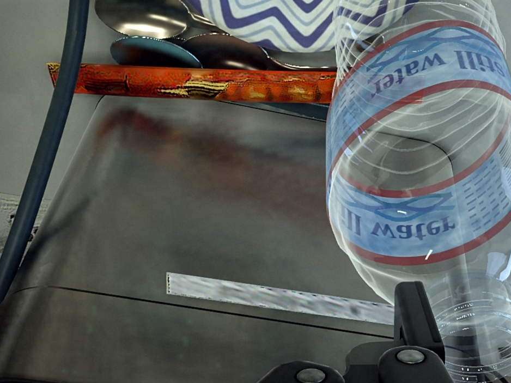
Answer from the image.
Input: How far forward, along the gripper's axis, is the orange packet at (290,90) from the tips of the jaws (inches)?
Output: 10
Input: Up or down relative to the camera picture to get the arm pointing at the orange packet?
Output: up
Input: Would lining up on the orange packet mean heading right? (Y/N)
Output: N
